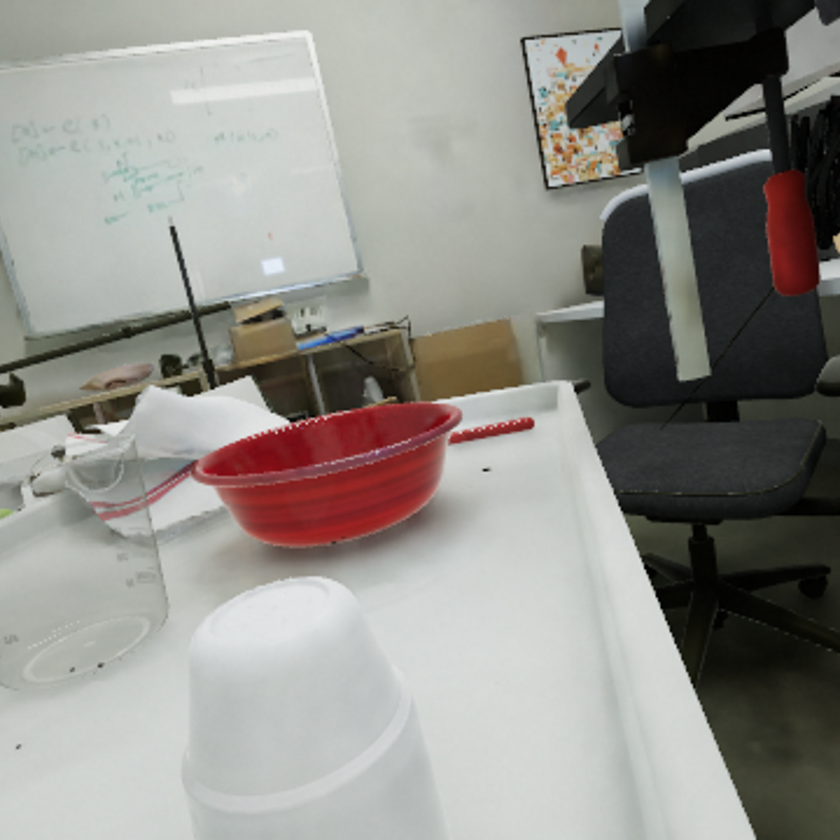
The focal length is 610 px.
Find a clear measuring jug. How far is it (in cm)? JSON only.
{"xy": [87, 598], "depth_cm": 23.2}
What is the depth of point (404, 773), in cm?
9.1
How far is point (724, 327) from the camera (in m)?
1.368
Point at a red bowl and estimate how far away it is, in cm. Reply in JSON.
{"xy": [362, 458], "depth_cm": 29.2}
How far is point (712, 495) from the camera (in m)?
1.079
